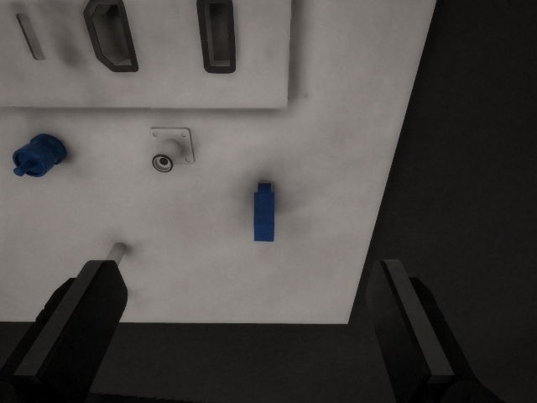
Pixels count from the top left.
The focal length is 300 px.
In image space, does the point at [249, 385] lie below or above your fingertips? Below.
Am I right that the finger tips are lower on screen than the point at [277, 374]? No.
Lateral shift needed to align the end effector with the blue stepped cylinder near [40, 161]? Left: 8.8 centimetres.
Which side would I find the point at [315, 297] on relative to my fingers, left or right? Right.
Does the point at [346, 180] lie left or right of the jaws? Right.
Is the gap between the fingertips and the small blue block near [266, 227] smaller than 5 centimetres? Yes.
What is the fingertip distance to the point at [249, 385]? ~24.2 centimetres.
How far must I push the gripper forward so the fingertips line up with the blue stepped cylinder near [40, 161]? ~3.8 centimetres.
